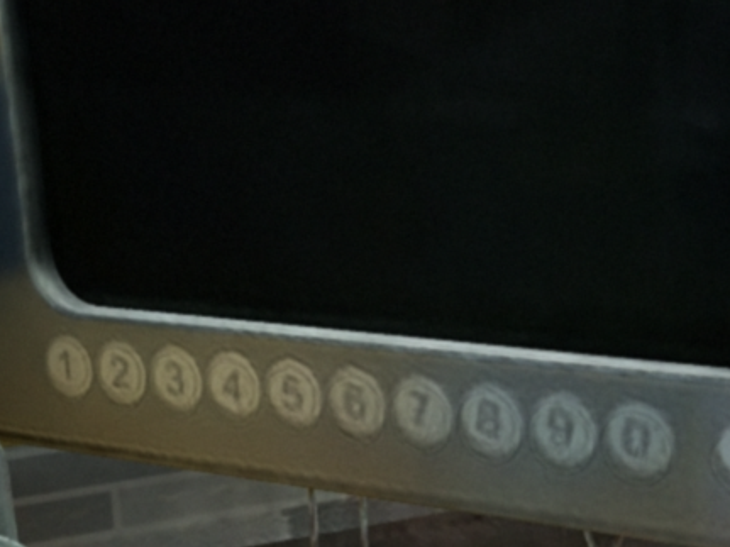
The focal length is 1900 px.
> Guess how far the spot at pixel (713, 461) is from the lens. [cm] Just the number.
36.3
> How much distance separates the camera from the spot at pixel (424, 244), in cm? Just the number.
39.8
> Quick one: depth of the spot at pixel (676, 248), in cm? Just the number.
36.6
> What's the range from the camera to the spot at pixel (685, 290), in cm? Just the number.
36.7
> What's the depth of the spot at pixel (412, 131) in this frame, in cm? Just the number.
39.4
> Depth estimate for the spot at pixel (287, 366), please. [cm] Just the number.
41.5
